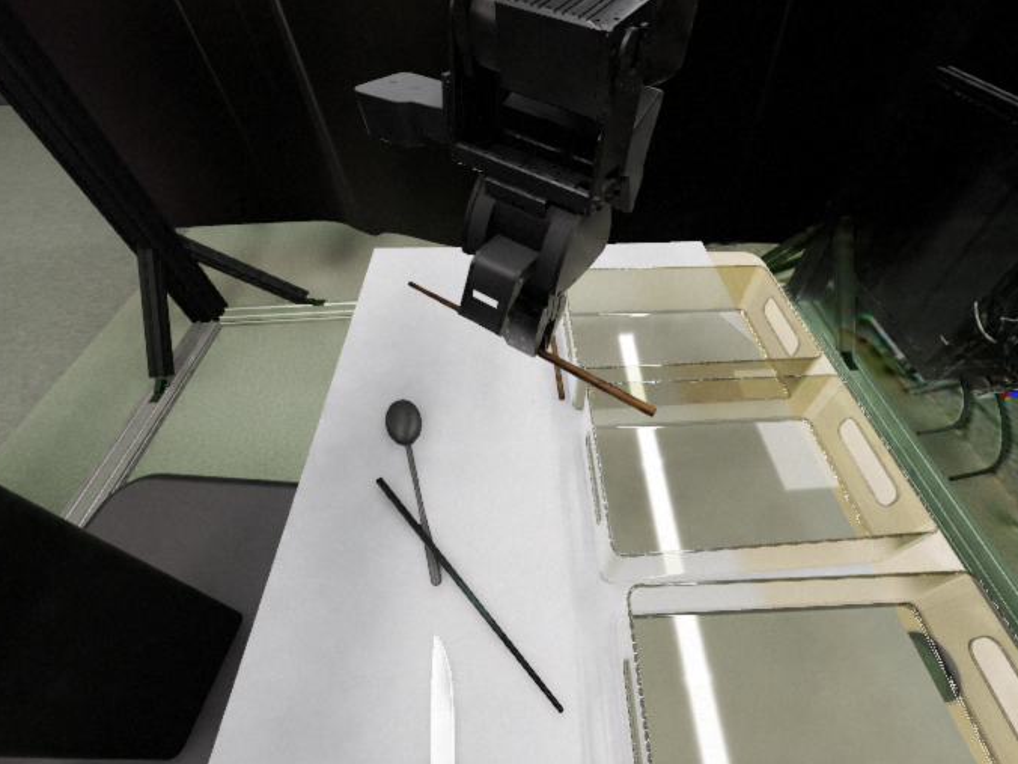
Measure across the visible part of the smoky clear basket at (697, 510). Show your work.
Actual size ≈ 27.1 cm
Edges: (587, 485), (897, 460)
Size in the image = √((897 − 587)² + (485 − 460)²) = 311 px
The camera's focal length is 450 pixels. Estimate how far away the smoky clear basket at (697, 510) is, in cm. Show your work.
Depth = focal length × actual size ÷ size in the image = 450 × 27.1 ÷ 311 = 39.2 cm
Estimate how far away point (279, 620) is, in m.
0.347
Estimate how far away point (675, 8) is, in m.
0.248
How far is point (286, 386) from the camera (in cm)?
128.6
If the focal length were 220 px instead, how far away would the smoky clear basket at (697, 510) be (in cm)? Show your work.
Depth = focal length × actual size ÷ size in the image = 220 × 27.1 ÷ 311 = 19.2 cm
